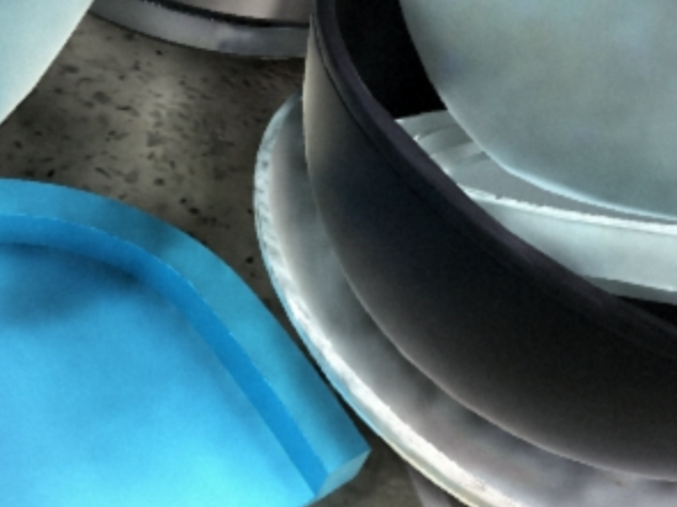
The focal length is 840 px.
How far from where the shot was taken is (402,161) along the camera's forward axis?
0.466 ft

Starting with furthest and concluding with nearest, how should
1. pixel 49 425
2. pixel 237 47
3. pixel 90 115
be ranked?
pixel 237 47
pixel 90 115
pixel 49 425

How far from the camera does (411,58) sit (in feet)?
0.810

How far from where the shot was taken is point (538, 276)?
0.132 metres

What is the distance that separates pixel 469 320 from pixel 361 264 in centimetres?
2.9

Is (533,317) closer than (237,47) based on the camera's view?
Yes

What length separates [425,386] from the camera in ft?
0.662

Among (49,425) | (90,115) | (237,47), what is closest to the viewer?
(49,425)

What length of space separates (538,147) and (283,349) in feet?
0.233

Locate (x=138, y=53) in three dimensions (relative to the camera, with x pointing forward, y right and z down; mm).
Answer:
(275, -65, -65)

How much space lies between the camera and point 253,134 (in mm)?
263

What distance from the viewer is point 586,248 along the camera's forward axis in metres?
0.129

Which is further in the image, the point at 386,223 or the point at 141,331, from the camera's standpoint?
the point at 141,331

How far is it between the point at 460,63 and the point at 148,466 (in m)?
0.100

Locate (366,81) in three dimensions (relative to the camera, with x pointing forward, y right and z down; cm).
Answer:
(23.2, 0.8, -4.7)

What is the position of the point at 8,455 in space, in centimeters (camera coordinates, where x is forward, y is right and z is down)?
(16.1, -6.3, 3.9)

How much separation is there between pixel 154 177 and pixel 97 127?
25mm

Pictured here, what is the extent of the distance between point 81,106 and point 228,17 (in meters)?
0.062

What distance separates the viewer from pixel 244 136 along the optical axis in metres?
0.261

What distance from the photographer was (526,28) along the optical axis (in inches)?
5.58

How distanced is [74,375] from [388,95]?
119 mm

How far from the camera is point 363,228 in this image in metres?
0.160

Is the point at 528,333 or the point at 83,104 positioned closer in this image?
the point at 528,333
